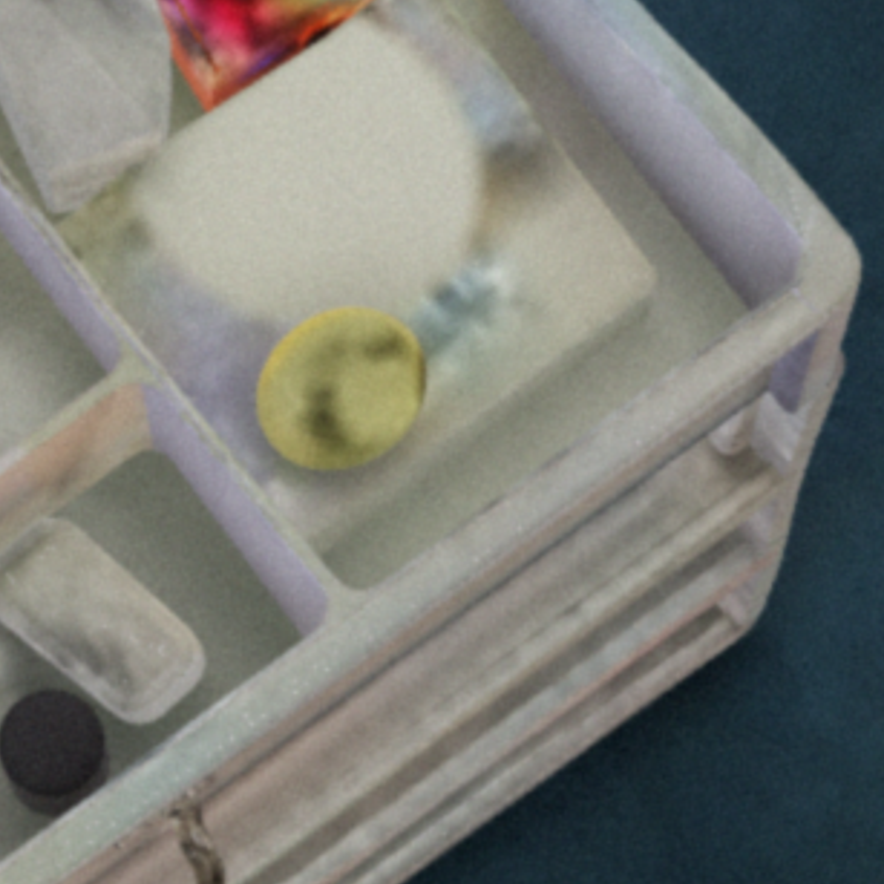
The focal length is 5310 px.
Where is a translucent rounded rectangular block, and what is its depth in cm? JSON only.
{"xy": [33, 583], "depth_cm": 74.2}
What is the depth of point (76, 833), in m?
0.702
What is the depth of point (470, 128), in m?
0.758
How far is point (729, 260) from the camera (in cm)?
76.2
